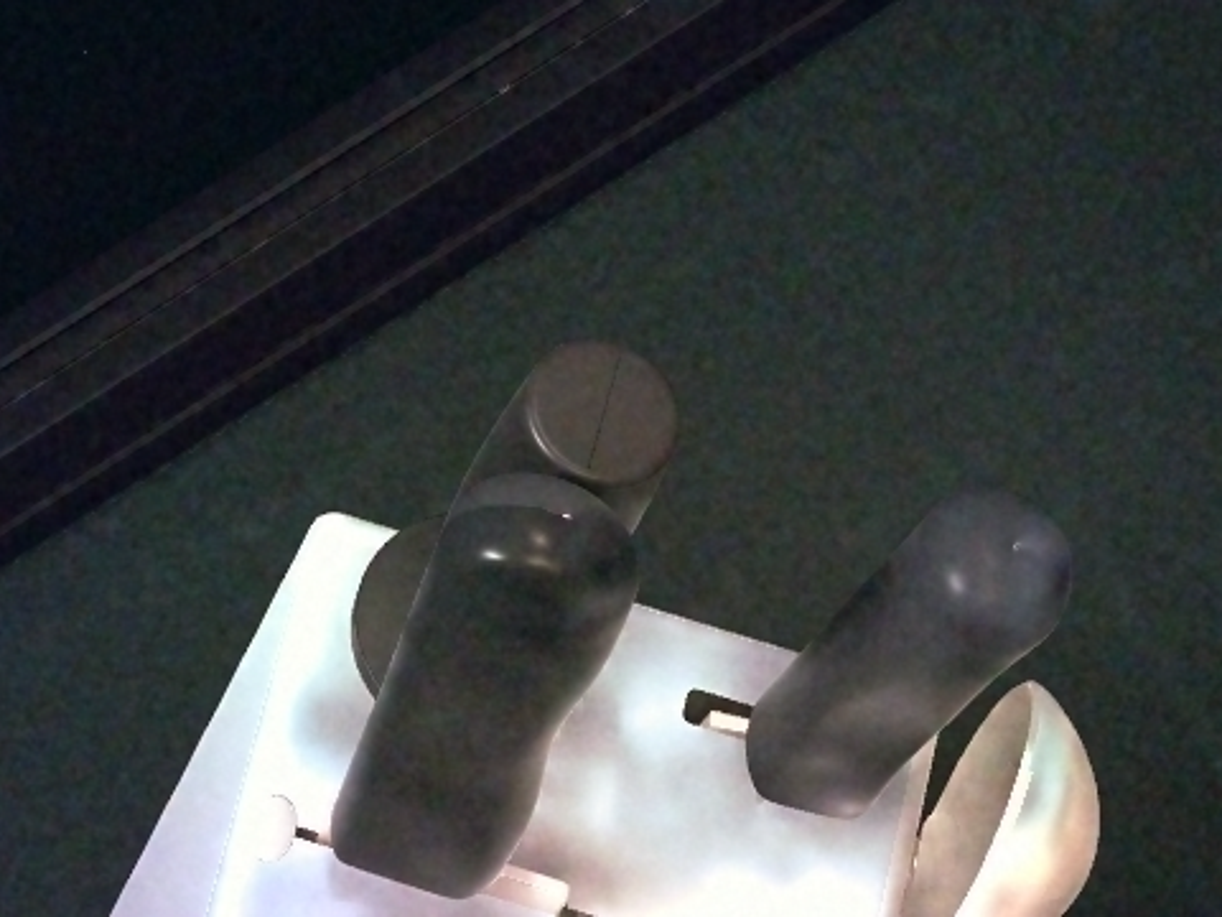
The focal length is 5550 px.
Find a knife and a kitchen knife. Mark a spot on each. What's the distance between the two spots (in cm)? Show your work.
Knife: pixel (935, 592), depth ≈ 49.0 cm
Kitchen knife: pixel (446, 829), depth ≈ 50.5 cm
Offset across the image ≈ 4.9 cm
Depth offset = 50.5 - 49.0 = 1.5 cm
Distance = √(offset across the image² + depth offset²) = √(4.9² + 1.5²) = 5.1 cm
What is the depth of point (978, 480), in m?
0.677
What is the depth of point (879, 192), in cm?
70.3
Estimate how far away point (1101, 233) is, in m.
0.690
